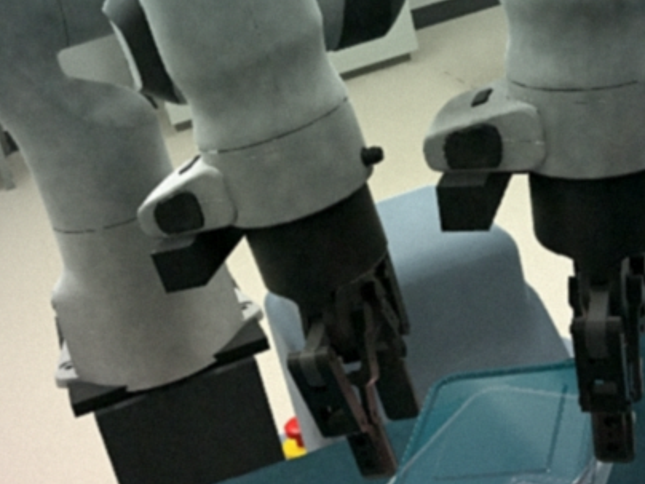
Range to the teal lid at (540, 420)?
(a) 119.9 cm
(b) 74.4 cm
b

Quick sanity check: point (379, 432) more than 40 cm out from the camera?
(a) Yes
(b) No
a

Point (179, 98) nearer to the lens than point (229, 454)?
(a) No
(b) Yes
b

